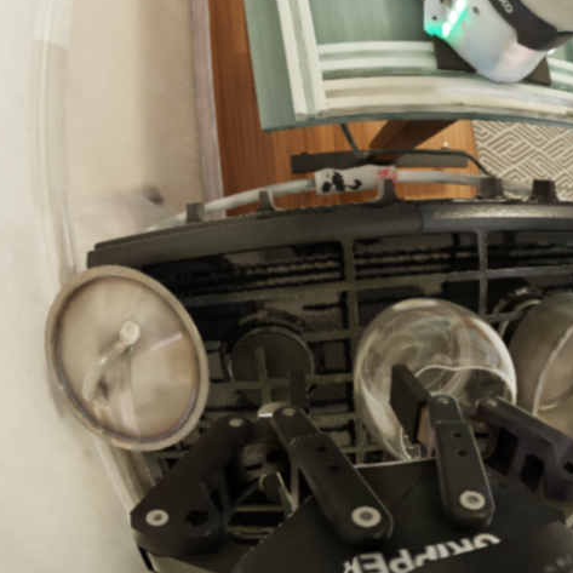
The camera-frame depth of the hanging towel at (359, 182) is 0.479 m.
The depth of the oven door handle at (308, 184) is 0.490 m.
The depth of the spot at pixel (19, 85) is 0.323 m.
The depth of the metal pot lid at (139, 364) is 0.303 m.
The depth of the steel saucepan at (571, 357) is 0.348 m.
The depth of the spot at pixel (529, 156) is 1.135 m.
